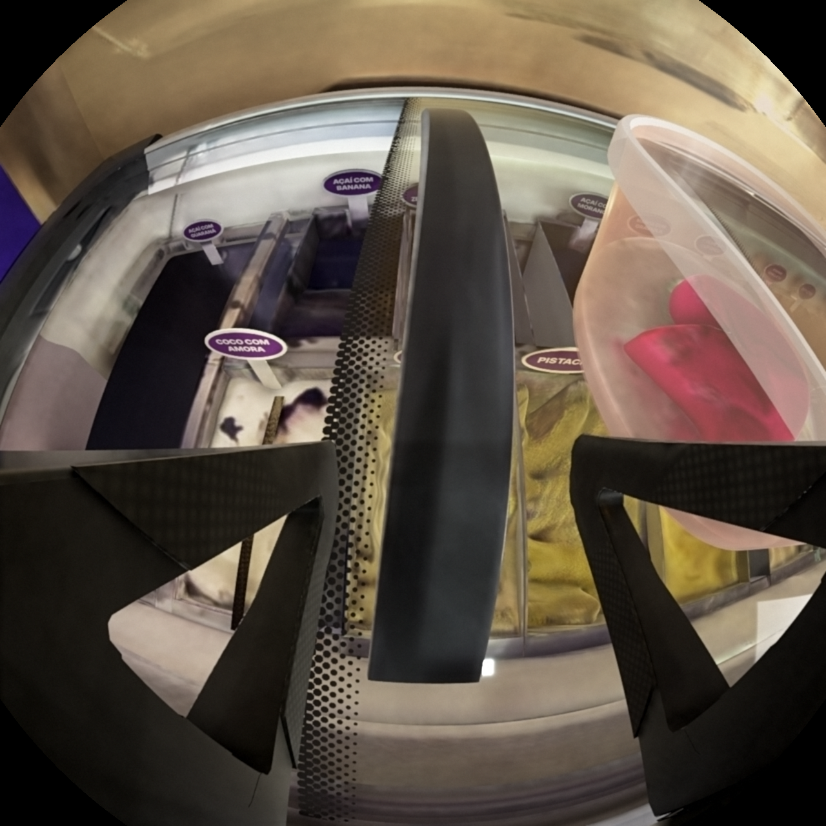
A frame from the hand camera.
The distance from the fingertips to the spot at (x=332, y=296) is 335 mm.
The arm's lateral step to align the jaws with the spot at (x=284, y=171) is 167 mm to the left.
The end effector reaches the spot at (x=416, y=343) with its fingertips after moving 9 mm to the left, 24 mm up and 16 mm forward.
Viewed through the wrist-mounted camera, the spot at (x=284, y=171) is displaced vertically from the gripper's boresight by 202 mm up.
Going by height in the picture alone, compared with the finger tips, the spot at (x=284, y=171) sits higher.
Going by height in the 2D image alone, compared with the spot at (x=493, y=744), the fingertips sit higher.
